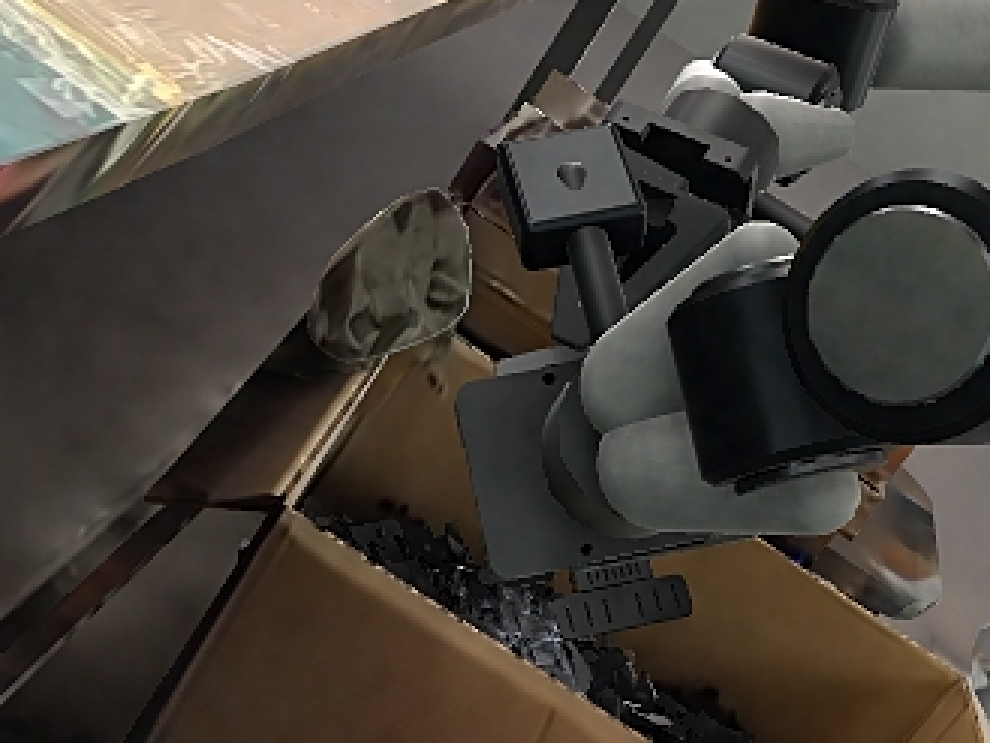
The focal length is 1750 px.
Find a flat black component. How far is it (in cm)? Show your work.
Pixel: (621, 594)
Edge pixels: (554, 608), (685, 581)
Span in pixels = √((685 - 554)² + (608 - 581)²) = 134 px
True span ≈ 5.0 cm
Distance from the camera = focal length · true span / span in pixels = 1750 · 5.0 / 134 = 65.3 cm
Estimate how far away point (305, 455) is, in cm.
122.3
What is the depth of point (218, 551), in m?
1.741
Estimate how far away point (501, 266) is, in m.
1.580
